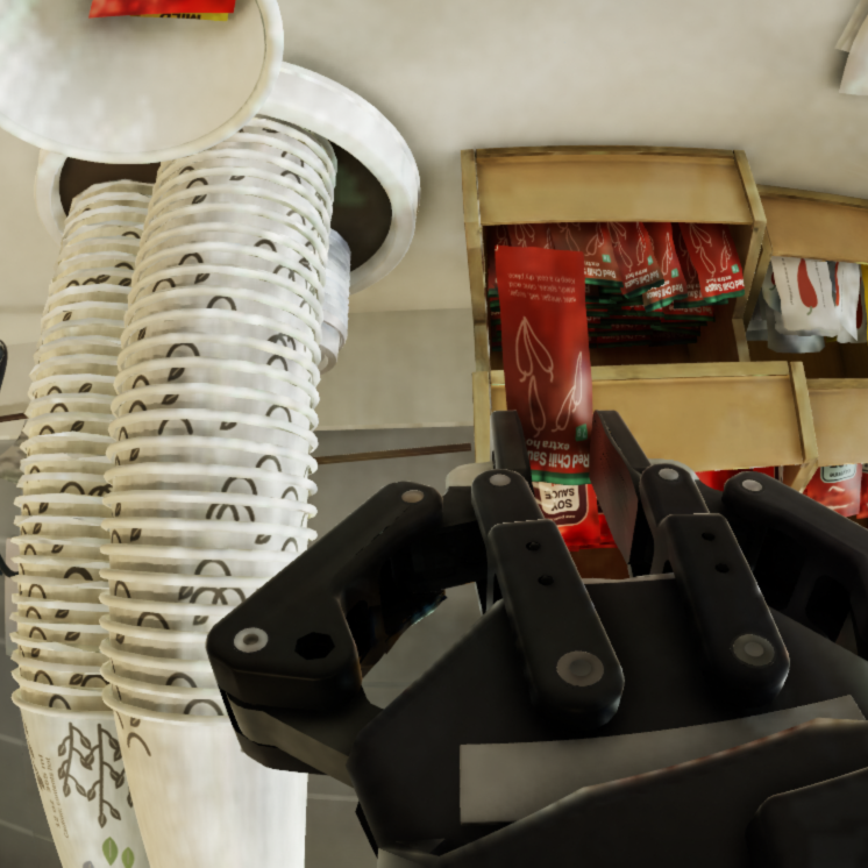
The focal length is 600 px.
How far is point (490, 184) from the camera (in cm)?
30.2
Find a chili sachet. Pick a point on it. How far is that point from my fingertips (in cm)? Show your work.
Where the fingertips would meet: at (552, 445), depth ≈ 17.0 cm
Chili sachet: at (550, 313), depth ≈ 17.0 cm
Ahead = object depth − fingertip depth = 17.0 − 17.0 = 0.0 cm
Right of the fingertips ≈ 0.0 cm
Down from the fingertips ≈ -3.8 cm
Distance = √(ahead² + right² + down²) = √(0.0² + 0.0² + (-3.8)²) = 3.8 cm
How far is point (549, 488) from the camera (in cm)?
28.8
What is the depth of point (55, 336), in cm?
25.2
